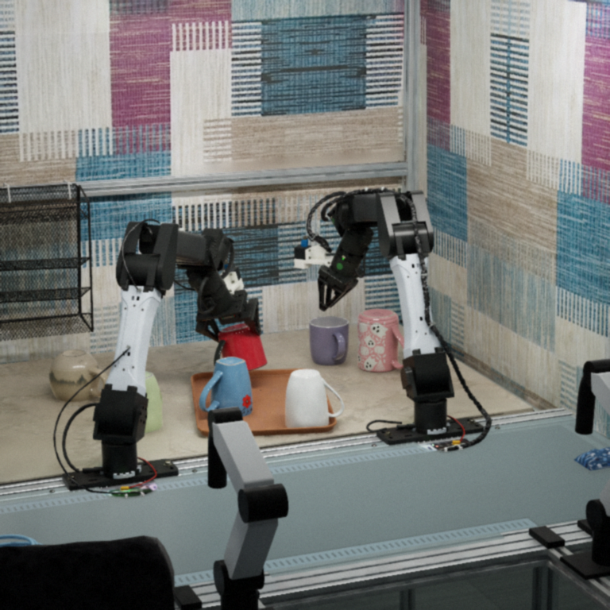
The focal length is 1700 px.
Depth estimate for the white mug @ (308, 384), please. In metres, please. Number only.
3.23
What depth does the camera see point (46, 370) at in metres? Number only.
3.65
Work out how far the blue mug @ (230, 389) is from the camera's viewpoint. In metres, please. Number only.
3.31
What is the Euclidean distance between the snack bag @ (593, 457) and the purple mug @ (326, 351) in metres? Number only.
0.78
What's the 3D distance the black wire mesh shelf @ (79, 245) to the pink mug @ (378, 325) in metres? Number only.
0.68
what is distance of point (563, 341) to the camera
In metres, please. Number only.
3.36
